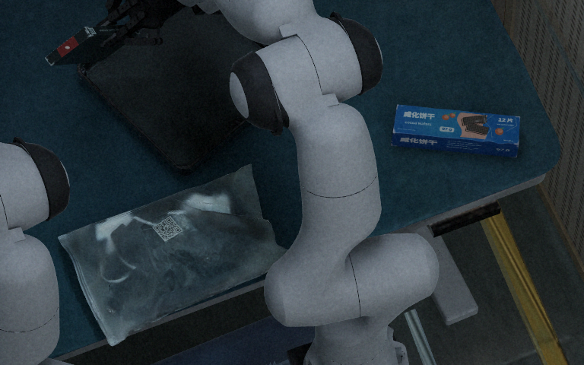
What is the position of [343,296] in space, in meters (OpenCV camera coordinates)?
(0.073, 0.164, 3.096)

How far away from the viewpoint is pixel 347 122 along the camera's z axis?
295.6 cm

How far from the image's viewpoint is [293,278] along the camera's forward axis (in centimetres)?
308.9

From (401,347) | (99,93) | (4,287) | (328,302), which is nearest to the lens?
(4,287)

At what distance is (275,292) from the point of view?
10.177 ft

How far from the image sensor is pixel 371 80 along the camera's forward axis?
118.53 inches

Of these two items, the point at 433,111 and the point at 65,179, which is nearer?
the point at 65,179

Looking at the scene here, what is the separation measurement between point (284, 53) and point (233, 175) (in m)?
0.632

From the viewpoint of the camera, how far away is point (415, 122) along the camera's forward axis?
3.611m

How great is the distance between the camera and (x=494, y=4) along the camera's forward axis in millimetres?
4187

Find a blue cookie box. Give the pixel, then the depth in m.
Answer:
(455, 138), 3.597 m

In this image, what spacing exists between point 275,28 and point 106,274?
66.4 centimetres

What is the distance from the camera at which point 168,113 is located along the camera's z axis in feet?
12.067

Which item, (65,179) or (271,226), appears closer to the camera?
(65,179)

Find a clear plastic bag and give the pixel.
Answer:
[156,242]

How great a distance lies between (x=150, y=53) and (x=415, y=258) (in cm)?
82.2

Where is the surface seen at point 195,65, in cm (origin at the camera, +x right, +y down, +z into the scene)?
(-16.5, -20.2, 372.2)

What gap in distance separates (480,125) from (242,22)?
68.5 centimetres

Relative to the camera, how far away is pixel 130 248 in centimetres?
350.8
